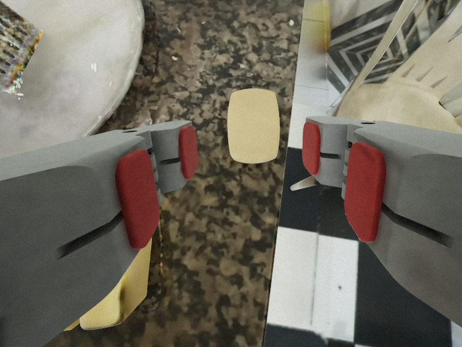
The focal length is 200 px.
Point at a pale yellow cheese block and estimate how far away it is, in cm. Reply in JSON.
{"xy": [248, 124], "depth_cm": 20.1}
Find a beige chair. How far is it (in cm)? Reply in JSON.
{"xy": [386, 101], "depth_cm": 64.2}
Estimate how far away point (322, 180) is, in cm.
11.2
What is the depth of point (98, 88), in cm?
22.9
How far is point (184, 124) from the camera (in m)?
0.124
